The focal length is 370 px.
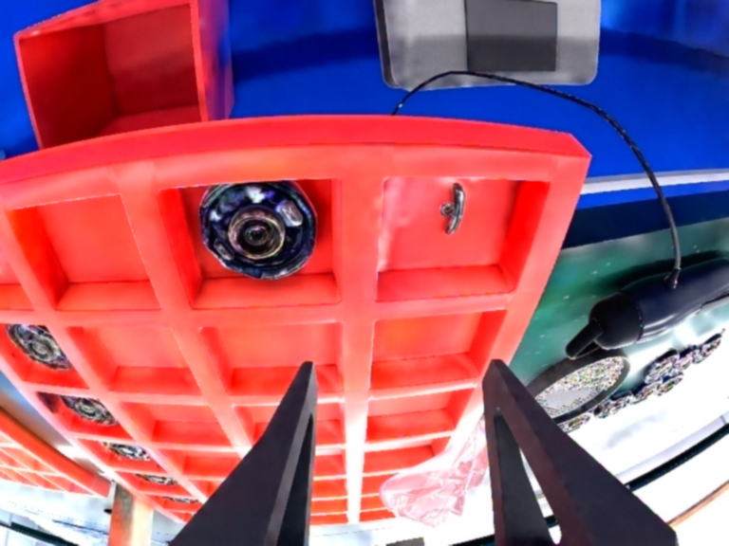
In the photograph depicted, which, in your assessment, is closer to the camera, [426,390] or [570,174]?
[570,174]

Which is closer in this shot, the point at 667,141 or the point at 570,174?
the point at 570,174

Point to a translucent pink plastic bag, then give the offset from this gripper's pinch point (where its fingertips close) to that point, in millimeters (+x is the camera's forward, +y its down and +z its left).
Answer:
[430, 500], offset (172, 171, -46)

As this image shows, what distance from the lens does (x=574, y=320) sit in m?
0.234

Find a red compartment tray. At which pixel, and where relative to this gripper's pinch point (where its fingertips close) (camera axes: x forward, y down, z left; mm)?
[41,470], offset (195, 228, 435)

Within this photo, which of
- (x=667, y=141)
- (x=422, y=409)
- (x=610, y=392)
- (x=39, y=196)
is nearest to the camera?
(x=39, y=196)

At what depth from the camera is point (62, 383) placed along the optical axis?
0.609 feet

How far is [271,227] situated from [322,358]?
0.328 feet

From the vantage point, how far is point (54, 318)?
14.7cm

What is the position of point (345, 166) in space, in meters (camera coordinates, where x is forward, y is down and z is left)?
(0.121, -0.036, 0.006)

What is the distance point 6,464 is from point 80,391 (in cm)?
40.6

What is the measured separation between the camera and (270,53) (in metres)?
0.719

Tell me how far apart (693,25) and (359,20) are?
108.5cm

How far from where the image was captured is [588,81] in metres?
0.643

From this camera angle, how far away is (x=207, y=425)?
252 millimetres

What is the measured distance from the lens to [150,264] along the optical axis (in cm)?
13.6

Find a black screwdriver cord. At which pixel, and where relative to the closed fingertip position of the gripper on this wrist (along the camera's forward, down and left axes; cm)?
(658, 191), offset (5.7, -7.9, -16.3)

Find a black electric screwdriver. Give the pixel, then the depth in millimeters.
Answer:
(655, 299), 185 millimeters

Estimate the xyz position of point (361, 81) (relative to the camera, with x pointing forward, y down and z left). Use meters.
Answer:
(0.793, -0.446, 0.008)

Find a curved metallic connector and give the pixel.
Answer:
(458,188)

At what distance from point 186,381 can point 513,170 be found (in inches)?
8.18

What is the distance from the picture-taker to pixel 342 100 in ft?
2.687
